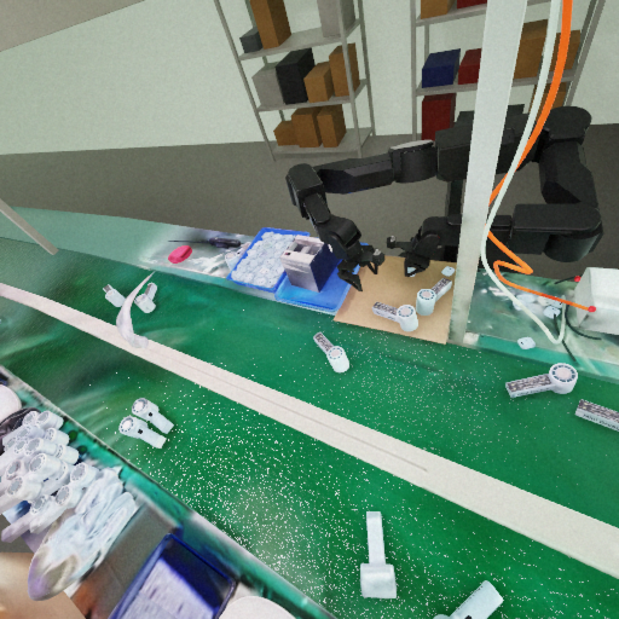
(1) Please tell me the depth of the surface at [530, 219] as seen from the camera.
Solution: Seen from the camera, the surface at [530, 219] lies at a depth of 77.1 cm.
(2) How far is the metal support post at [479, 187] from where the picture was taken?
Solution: As far as I can tell, the metal support post at [479, 187] is 54.6 cm from the camera.
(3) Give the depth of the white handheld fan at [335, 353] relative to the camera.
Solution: Measured from the camera, the white handheld fan at [335, 353] is 93.8 cm away.
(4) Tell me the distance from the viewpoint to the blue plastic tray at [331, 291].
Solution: In camera coordinates, the blue plastic tray at [331, 291] has a depth of 114.5 cm.
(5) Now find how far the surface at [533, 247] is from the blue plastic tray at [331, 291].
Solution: A straight line from the blue plastic tray at [331, 291] to the surface at [533, 247] would be 59.1 cm long.
